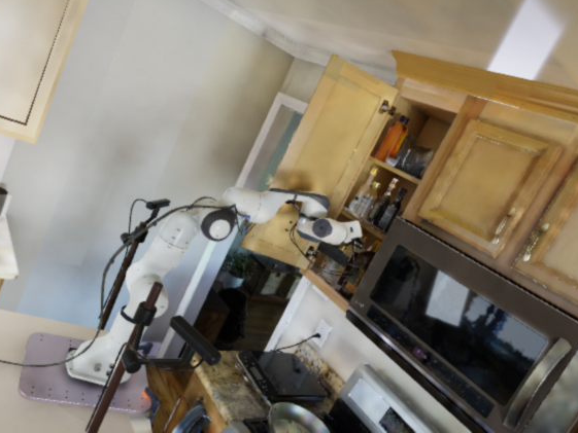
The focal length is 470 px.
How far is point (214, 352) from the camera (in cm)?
108.5
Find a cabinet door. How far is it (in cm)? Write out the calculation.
Location: (485, 175)
Edge pixels: (458, 237), (518, 131)
Apparent size = sqrt((518 - 458)^2 + (237 - 131)^2) = 122 px
Real size ≈ 38.8 cm
Depth = focal length * real size / apparent size = 470 * 38.8 / 122 = 149.5 cm
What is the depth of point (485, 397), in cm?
131.9
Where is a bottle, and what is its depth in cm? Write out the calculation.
Location: (371, 195)
Edge pixels: (360, 215), (377, 182)
Apparent size = sqrt((377 - 360)^2 + (215 - 182)^2) = 37 px
Real size ≈ 15.9 cm
Depth = focal length * real size / apparent size = 470 * 15.9 / 37 = 202.0 cm
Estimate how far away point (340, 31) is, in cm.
203.4
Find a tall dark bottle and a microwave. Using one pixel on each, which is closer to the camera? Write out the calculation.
Tall dark bottle: pixel (384, 203), depth ≈ 190.4 cm
Microwave: pixel (502, 369), depth ≈ 130.3 cm
Depths: 130.3 < 190.4
Answer: microwave
